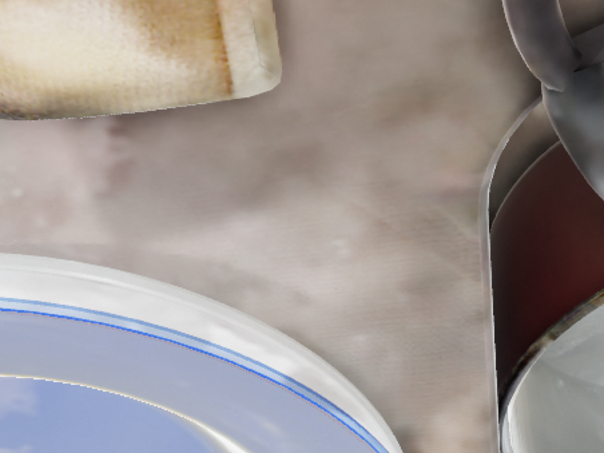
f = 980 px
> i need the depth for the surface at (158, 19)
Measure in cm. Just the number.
19.9
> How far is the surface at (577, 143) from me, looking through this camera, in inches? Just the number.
8.3
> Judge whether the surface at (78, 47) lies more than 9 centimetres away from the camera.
yes
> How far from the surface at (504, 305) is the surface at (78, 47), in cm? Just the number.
22.4
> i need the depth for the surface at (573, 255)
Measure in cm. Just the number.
34.3
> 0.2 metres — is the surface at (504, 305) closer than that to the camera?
no
